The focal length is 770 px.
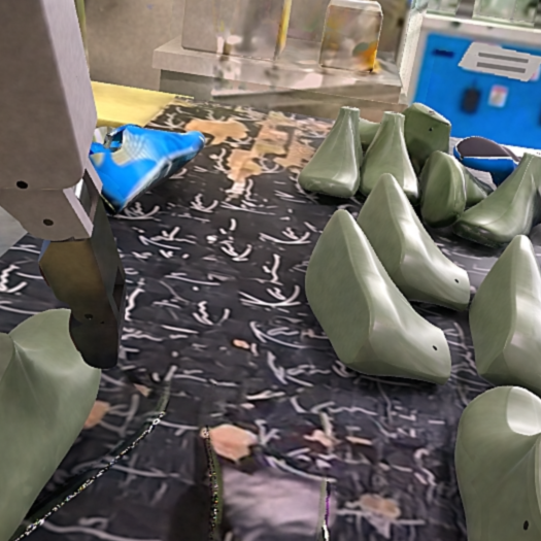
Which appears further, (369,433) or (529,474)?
(369,433)

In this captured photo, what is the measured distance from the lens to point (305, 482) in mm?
535

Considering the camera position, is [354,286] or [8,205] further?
[354,286]

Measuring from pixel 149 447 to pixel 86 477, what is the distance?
53 mm

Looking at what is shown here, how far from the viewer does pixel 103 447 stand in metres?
0.534

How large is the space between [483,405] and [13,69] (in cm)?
44.0

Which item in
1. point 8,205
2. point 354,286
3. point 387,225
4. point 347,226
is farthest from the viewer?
point 387,225

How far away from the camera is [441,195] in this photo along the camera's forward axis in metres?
0.989

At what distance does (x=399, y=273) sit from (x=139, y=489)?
36.3cm

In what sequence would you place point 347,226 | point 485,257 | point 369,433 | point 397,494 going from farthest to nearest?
point 485,257 > point 347,226 > point 369,433 > point 397,494

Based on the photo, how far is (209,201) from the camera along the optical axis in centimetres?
99.8

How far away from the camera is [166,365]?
63.7 cm

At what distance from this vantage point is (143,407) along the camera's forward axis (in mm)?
581

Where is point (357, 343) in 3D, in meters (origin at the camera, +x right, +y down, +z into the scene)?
(0.070, 0.059, 0.632)

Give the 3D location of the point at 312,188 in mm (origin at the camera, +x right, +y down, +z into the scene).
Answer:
(57, -111, 1033)

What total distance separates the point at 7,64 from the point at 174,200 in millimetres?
700

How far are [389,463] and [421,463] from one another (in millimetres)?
25

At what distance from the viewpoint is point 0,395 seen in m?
0.421

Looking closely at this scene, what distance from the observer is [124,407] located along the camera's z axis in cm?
57.8

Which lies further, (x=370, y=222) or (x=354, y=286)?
(x=370, y=222)

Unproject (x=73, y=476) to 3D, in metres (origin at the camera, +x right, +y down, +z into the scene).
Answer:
(-0.129, 0.134, 0.504)

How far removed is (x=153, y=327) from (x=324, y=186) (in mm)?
414

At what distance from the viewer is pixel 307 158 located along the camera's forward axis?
1.239 metres
